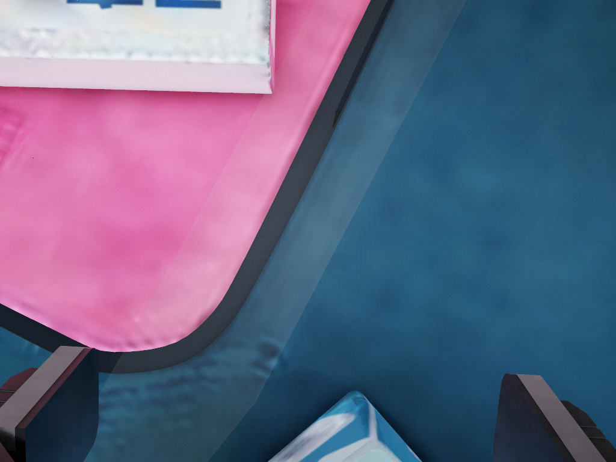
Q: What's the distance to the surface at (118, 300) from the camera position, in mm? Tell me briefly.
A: Around 254 mm.
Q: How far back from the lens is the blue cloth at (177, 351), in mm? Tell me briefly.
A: Approximately 250 mm.
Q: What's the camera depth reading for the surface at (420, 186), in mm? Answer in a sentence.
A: It's about 262 mm away.
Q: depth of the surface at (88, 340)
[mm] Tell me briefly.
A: About 252 mm.
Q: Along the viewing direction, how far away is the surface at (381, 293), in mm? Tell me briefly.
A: Roughly 258 mm.
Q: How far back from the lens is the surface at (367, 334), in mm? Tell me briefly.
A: 257 mm.
